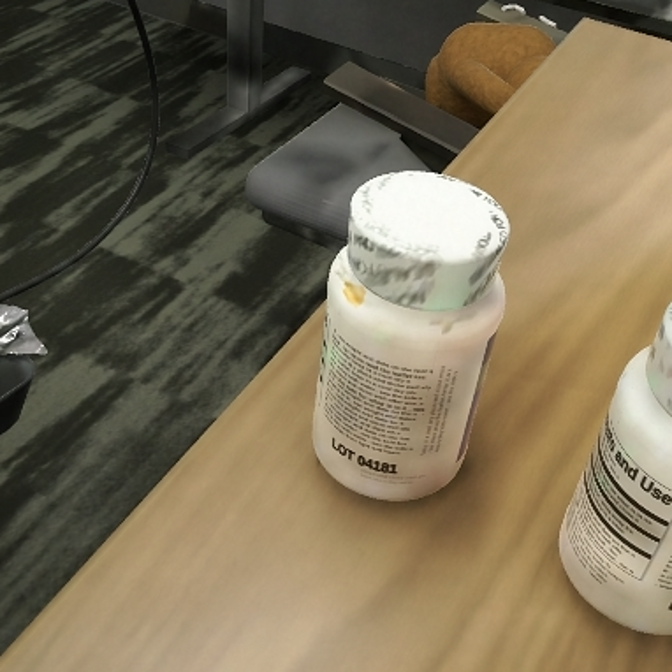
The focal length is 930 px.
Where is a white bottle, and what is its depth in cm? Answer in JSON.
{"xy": [377, 401], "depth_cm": 23.9}
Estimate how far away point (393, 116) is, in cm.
117.8
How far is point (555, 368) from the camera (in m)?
0.316
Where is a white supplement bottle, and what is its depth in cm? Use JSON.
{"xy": [657, 519], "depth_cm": 21.4}
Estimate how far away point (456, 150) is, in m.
1.163
